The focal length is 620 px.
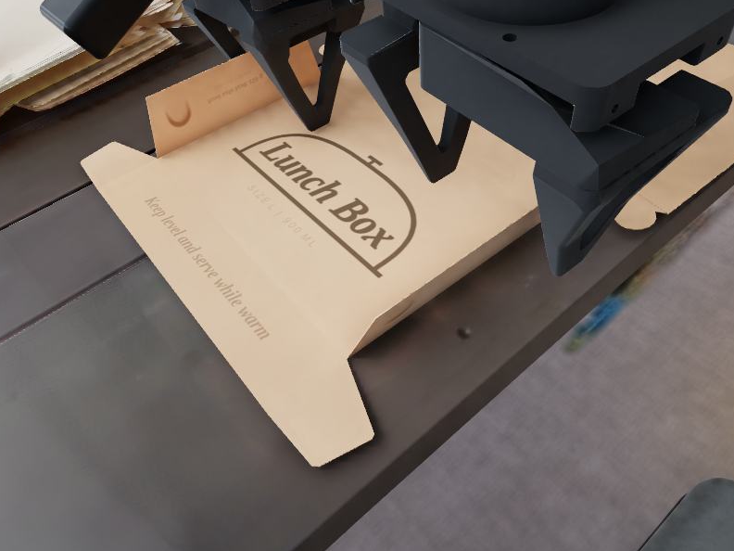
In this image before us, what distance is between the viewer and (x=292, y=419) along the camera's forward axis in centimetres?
24.3

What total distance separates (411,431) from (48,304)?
191 mm

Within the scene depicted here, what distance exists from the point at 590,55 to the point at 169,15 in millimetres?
410

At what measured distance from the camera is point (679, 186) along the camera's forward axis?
0.302 m

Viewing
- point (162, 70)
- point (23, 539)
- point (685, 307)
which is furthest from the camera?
point (685, 307)

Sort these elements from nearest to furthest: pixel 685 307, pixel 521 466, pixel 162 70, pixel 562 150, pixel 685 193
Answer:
1. pixel 562 150
2. pixel 685 193
3. pixel 162 70
4. pixel 521 466
5. pixel 685 307

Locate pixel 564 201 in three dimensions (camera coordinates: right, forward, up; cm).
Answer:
(5.5, 17.1, 2.0)

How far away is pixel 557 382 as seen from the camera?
99.5cm

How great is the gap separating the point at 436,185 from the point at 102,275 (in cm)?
17.7

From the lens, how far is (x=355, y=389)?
24.8 cm

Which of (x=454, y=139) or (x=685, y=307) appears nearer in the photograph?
(x=454, y=139)

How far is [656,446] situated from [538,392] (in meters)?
0.182

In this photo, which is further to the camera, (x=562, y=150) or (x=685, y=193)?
(x=685, y=193)

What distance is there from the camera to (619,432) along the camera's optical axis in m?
0.926

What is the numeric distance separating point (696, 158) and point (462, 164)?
119 millimetres

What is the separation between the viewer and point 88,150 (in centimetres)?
39.5

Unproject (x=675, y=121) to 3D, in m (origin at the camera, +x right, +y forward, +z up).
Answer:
(0.085, 0.168, 0.042)

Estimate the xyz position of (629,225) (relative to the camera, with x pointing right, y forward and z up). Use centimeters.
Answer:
(12.3, 28.8, 2.3)

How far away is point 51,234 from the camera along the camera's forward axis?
342 millimetres

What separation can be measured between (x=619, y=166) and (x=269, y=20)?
20.3 cm

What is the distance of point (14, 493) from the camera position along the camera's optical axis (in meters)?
0.239

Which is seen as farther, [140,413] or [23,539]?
[140,413]

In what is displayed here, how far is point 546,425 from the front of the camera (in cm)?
94.8
